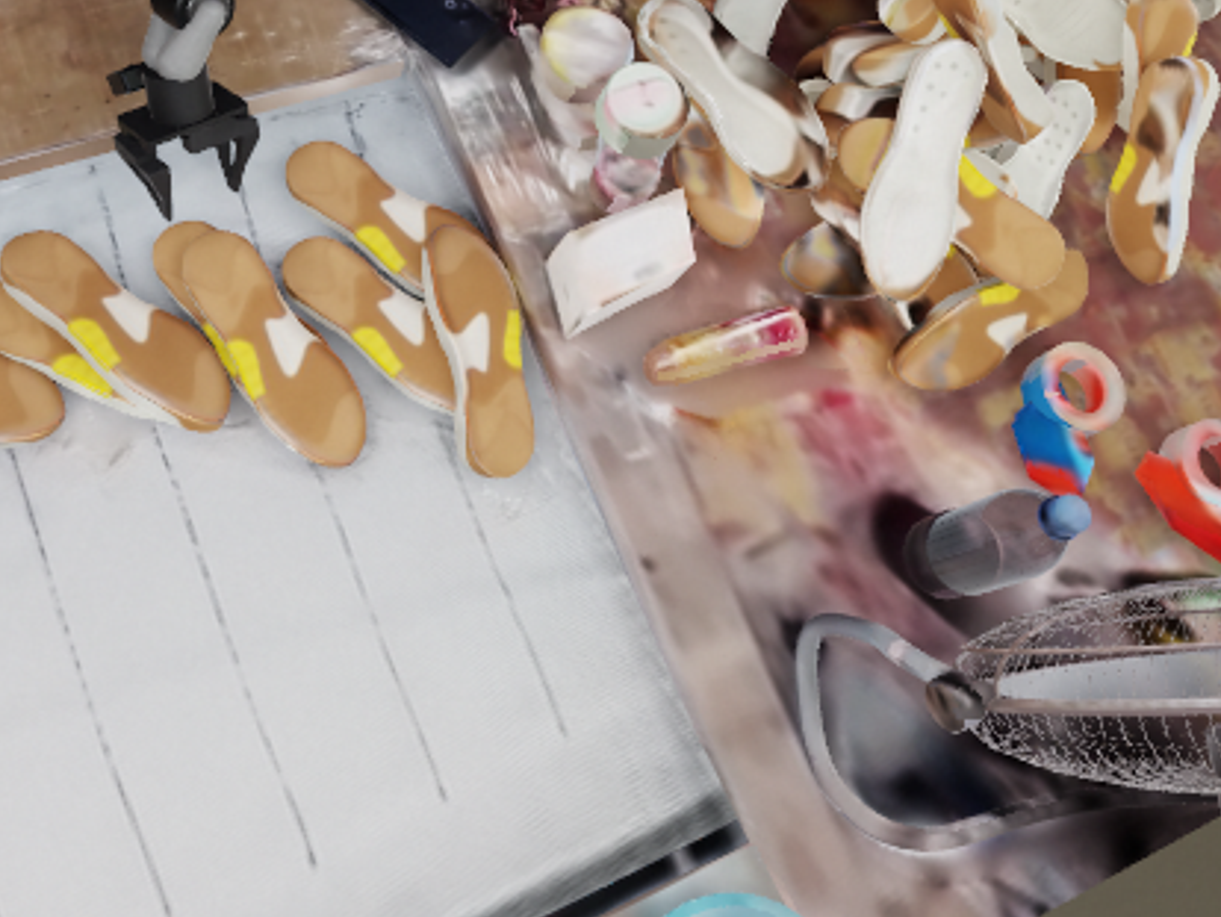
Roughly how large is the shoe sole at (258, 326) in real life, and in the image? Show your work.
Physical size ≈ 26.9 cm
Endpoints: (198, 236), (350, 463)
Apparent size = √((350 - 198)² + (463 - 236)²) = 273 px
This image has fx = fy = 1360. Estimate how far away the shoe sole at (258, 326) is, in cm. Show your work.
Distance = focal length · physical size / apparent size = 1360 · 26.9 / 273 = 134.0 cm
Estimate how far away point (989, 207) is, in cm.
141.0
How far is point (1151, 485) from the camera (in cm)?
147.3
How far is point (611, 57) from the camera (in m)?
1.409
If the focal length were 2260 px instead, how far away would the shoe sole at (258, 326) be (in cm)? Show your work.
Distance = focal length · physical size / apparent size = 2260 · 26.9 / 273 = 222.7 cm
